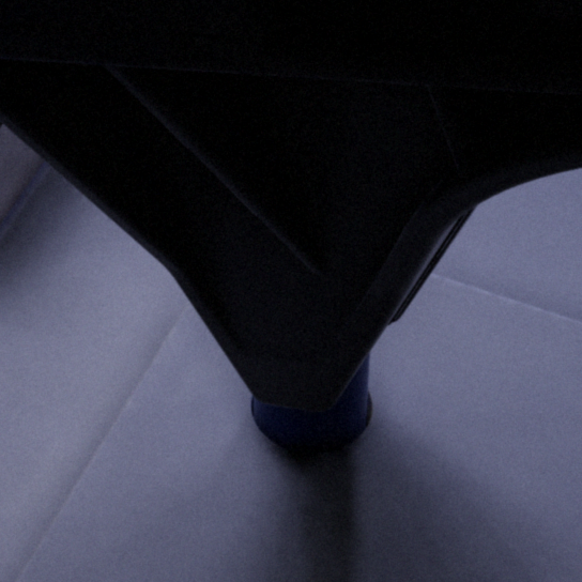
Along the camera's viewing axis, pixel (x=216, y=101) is 308 millimetres out.
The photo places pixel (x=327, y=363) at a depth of 343 millimetres.
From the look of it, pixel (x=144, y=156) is 332 millimetres from the camera.
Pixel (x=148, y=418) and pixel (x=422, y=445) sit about 38 millimetres from each other.
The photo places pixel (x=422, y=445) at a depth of 371 millimetres.
